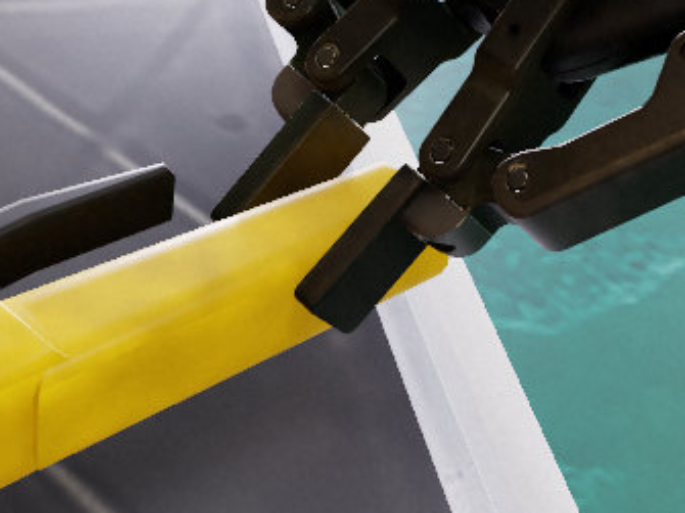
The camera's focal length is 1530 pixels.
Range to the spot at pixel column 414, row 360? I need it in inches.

Roughly 17 inches from the viewpoint.

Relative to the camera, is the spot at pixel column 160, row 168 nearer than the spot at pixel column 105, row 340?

no

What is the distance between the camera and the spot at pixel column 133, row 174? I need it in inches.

I'd estimate 14 inches.

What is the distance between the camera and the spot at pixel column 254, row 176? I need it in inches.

Estimated at 14 inches.

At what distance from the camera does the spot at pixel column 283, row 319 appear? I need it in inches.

Its depth is about 13 inches.

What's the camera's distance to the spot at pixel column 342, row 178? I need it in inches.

I'd estimate 14 inches.

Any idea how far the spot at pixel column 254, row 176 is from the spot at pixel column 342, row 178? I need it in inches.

The distance is about 1 inch.

